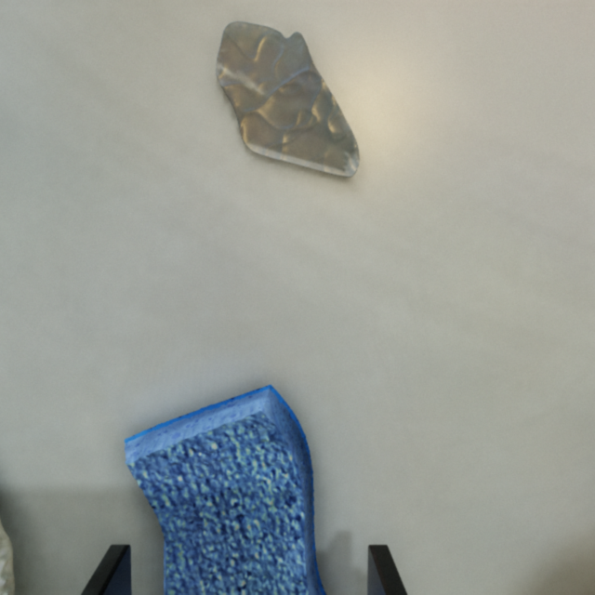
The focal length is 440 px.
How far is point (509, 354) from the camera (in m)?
0.184
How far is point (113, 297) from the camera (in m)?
0.179
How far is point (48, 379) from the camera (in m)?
0.181
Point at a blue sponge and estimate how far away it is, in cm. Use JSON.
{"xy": [204, 460], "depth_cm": 16.5}
